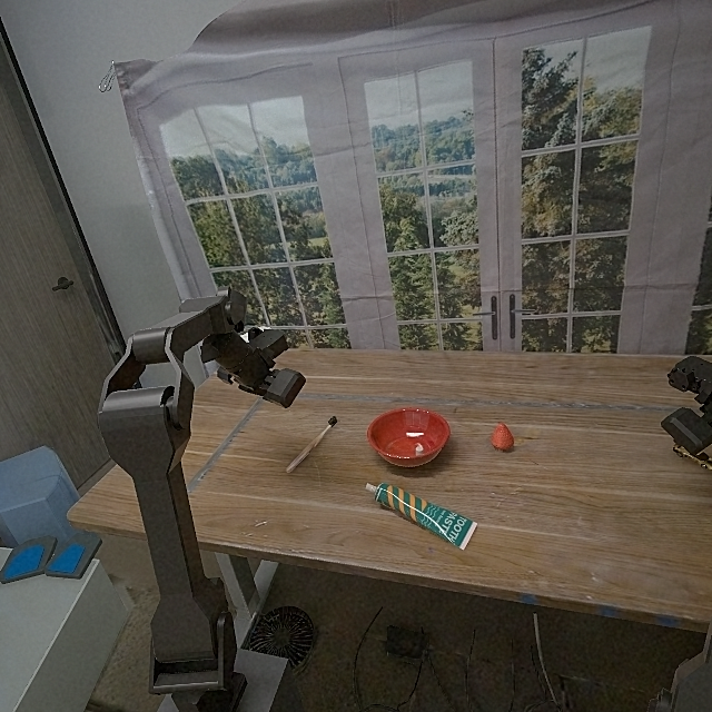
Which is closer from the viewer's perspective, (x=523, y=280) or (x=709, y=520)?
(x=709, y=520)

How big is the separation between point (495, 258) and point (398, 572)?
796 mm

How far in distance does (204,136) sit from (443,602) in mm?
1611

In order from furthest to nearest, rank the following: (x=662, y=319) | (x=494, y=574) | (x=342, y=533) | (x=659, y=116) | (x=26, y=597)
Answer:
(x=26, y=597), (x=662, y=319), (x=659, y=116), (x=342, y=533), (x=494, y=574)

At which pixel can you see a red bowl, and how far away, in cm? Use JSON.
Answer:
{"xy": [386, 432], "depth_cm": 97.9}

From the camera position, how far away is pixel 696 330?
114.6cm

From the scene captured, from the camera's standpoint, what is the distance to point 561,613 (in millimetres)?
1496

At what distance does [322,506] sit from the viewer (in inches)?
33.23

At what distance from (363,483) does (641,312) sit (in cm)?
82.4

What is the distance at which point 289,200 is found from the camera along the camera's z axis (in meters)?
1.219

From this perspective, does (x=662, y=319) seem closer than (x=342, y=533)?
No

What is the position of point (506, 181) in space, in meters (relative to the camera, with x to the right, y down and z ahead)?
(0.354, -0.409, 1.088)

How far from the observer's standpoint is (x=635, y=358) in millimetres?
1167

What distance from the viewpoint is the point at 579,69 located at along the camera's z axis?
3.146 ft

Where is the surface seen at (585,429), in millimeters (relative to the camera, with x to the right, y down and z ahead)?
(469, 151, 947)

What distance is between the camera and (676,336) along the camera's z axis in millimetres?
1158

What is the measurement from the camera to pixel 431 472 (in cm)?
89.1

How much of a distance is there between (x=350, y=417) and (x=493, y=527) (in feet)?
1.394
